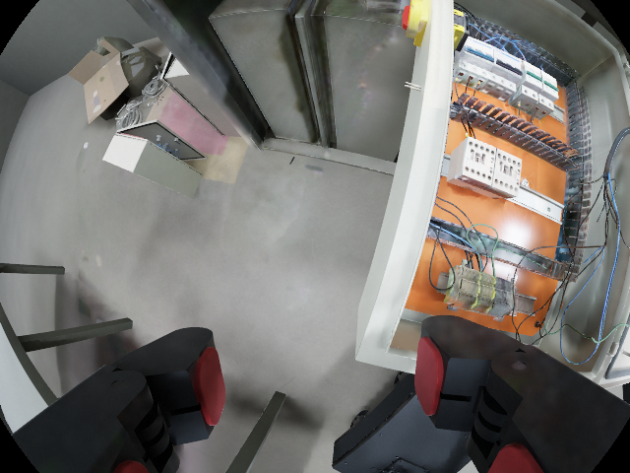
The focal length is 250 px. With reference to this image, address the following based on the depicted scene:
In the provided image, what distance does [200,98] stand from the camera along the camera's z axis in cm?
90.1

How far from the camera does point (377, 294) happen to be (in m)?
0.219

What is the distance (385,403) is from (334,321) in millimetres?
460

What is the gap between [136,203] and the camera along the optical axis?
1.369 meters

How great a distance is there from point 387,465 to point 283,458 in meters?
0.767

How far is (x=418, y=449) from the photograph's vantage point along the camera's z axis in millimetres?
654

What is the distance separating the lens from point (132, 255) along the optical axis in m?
1.331

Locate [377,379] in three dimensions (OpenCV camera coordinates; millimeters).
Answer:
(313, 717, 1086)

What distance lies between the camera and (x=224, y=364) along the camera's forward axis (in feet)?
3.887

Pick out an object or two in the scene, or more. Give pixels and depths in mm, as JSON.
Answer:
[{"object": "rotary switch", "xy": [417, 22], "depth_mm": 225}]

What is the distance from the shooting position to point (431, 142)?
0.200m

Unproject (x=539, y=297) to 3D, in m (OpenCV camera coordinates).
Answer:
(0.404, 0.109, 0.312)

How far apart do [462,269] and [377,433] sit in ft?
2.523

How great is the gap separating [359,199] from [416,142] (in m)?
1.003

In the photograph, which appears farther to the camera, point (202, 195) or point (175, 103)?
point (175, 103)

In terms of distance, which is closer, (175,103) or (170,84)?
(170,84)

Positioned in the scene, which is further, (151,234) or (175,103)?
(175,103)

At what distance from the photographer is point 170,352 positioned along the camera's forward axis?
8.8cm
